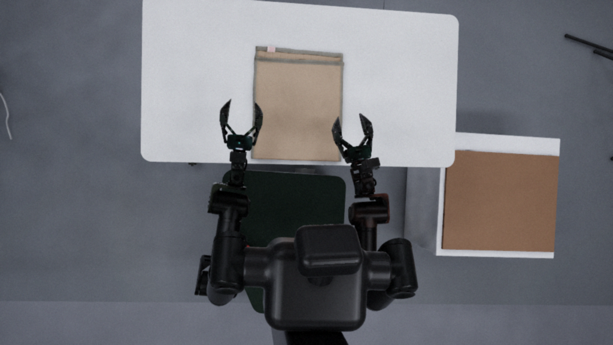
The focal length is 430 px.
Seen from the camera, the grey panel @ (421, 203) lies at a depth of 2.26m.
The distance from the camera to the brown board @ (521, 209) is 2.08m.
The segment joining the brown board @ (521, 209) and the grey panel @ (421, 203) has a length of 0.47m.
